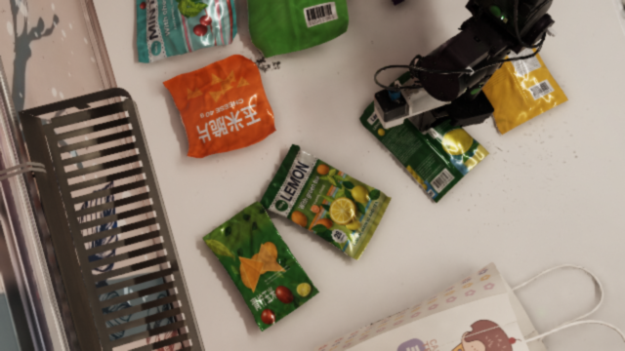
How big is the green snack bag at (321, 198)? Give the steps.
Physical size ≈ 15.8 cm
Endpoints: (276, 173), (375, 229)
Size in the image = √((375 - 276)² + (229 - 173)²) = 114 px
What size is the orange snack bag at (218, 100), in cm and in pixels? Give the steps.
Physical size ≈ 12.4 cm
Endpoints: (207, 65), (235, 150)
Size in the image = √((235 - 207)² + (150 - 65)²) = 89 px
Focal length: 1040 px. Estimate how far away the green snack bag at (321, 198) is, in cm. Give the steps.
Depth = focal length × physical size / size in the image = 1040 × 15.8 / 114 = 144.1 cm
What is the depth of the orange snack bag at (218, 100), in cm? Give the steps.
Depth = focal length × physical size / size in the image = 1040 × 12.4 / 89 = 144.9 cm
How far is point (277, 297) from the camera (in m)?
1.425
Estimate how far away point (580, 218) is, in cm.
137.5
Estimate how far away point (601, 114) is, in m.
1.382
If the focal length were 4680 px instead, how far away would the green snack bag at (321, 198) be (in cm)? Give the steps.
Depth = focal length × physical size / size in the image = 4680 × 15.8 / 114 = 648.6 cm
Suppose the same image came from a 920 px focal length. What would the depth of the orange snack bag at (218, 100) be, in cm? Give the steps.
Depth = focal length × physical size / size in the image = 920 × 12.4 / 89 = 128.2 cm
